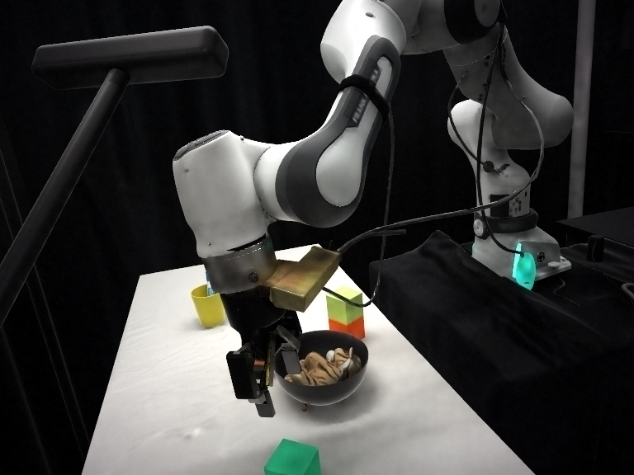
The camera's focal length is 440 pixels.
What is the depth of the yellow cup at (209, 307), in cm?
110.0
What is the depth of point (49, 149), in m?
1.443
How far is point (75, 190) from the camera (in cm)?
149.3
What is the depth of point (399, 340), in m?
0.908
